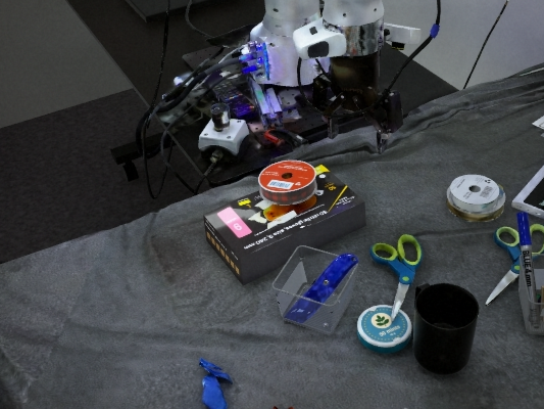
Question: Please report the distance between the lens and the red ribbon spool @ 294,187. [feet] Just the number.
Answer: 3.9

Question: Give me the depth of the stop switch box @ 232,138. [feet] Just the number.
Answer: 4.5

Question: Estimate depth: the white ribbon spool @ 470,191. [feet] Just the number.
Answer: 4.0

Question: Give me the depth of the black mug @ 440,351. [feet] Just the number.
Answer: 3.1

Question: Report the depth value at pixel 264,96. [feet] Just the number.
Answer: 5.0

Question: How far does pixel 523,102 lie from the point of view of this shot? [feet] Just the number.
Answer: 4.9

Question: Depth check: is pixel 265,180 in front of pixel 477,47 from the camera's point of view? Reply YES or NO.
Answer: YES

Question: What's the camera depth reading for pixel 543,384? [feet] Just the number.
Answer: 3.2

